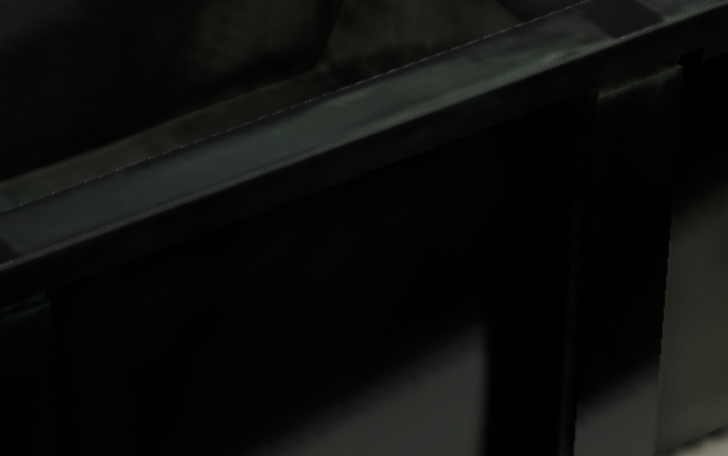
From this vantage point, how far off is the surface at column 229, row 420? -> Somewhere near 0.544 m.
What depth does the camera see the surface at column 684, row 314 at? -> Depth: 0.586 m.
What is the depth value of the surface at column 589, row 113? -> The surface at column 589, row 113 sits about 0.541 m away.
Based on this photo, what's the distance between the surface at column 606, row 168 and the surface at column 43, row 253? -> approx 0.081 m
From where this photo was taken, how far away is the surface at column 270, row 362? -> It's 0.543 m away.
